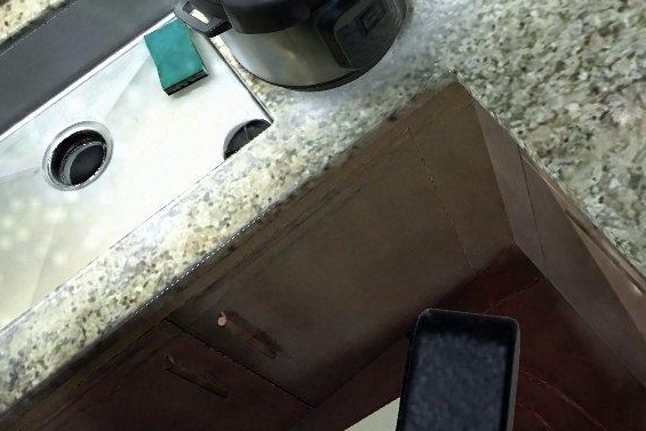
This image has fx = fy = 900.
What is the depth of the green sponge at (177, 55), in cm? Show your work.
Real size ~ 6.7 cm
Opposite edges: (155, 65), (196, 47)
Size in the image = sqrt((196 - 155)**2 + (65 - 47)**2) = 45 px
Distance = focal length * real size / size in the image = 900 * 6.7 / 45 = 134.0 cm
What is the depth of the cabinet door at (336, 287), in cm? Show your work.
Real size ~ 39.8 cm
Opposite edges: (239, 364), (443, 205)
Size in the image = sqrt((443 - 239)**2 + (364 - 205)**2) = 259 px
Distance = focal length * real size / size in the image = 900 * 39.8 / 259 = 138.3 cm
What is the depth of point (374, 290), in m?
1.510
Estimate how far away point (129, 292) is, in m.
1.053
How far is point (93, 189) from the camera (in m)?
1.325
